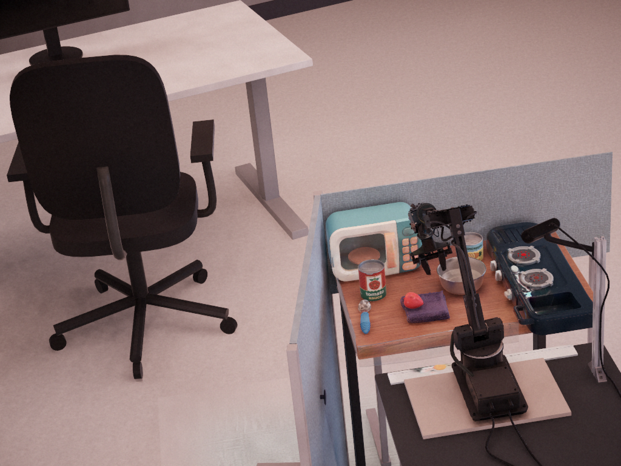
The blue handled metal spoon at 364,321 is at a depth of 3.03 m.
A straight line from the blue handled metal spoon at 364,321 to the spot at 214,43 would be 1.99 m long.
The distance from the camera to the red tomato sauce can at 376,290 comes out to 3.12 m.
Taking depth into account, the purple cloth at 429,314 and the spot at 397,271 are 0.23 m apart.
